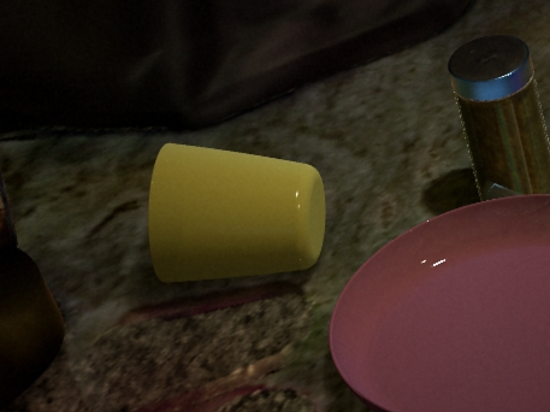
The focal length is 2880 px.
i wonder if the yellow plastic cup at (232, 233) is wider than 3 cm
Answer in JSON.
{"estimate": true}

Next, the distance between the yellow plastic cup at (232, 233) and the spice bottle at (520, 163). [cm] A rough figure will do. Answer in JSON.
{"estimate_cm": 16}

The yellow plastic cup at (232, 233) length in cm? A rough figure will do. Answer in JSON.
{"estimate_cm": 10}

